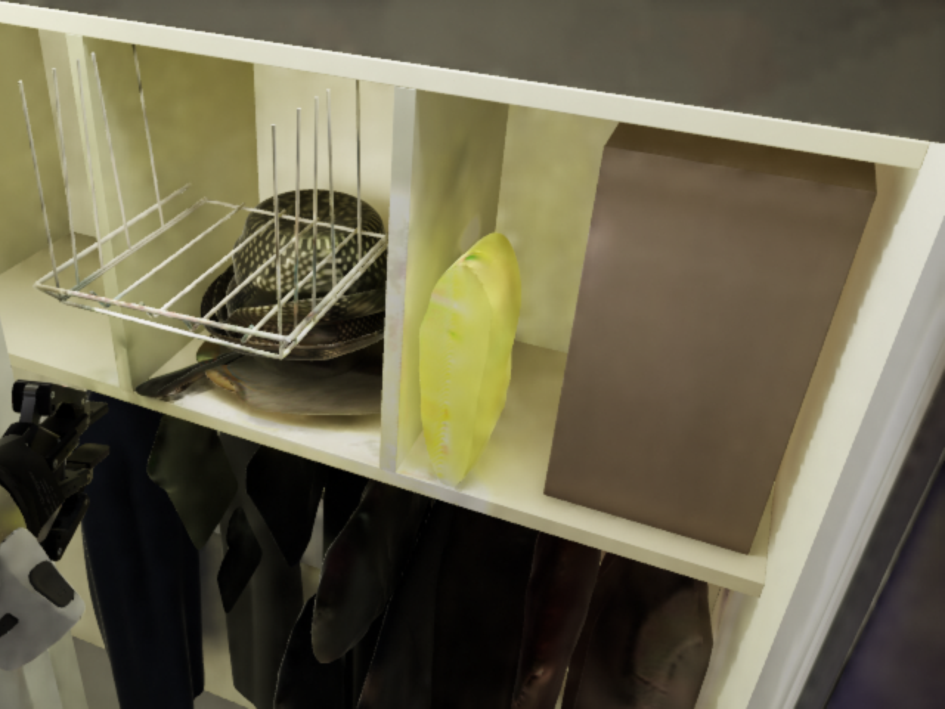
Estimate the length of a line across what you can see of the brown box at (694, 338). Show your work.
Real size ≈ 19.9 cm
Endpoints: (574, 317), (817, 360)
Apparent size = sqrt((817 - 574)^2 + (360 - 317)^2) = 247 px
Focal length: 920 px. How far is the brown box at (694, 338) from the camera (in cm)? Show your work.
Distance from the camera = focal length * real size / apparent size = 920 * 19.9 / 247 = 74.1 cm
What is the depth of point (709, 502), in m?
0.857
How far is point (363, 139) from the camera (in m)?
1.122
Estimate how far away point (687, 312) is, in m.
0.771
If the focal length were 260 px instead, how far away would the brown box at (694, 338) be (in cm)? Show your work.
Distance from the camera = focal length * real size / apparent size = 260 * 19.9 / 247 = 20.9 cm
